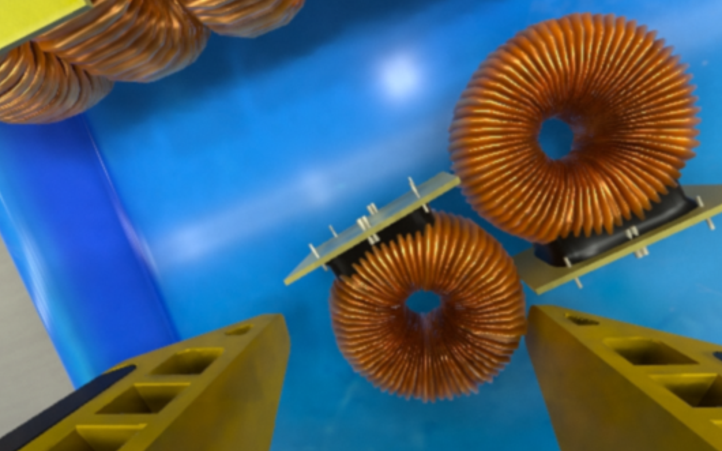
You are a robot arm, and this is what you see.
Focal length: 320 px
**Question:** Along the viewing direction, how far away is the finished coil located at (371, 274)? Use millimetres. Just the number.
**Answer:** 82

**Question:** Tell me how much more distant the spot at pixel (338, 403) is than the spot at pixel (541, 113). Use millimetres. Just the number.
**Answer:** 48

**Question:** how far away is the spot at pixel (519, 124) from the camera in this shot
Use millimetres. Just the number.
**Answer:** 72

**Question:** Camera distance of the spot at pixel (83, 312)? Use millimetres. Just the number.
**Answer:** 109

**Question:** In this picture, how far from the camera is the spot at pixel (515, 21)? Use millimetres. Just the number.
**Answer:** 92

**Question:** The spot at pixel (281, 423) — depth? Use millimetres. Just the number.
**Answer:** 127

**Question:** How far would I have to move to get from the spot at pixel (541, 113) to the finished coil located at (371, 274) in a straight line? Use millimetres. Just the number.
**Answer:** 56

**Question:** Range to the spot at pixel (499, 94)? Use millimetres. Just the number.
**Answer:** 72

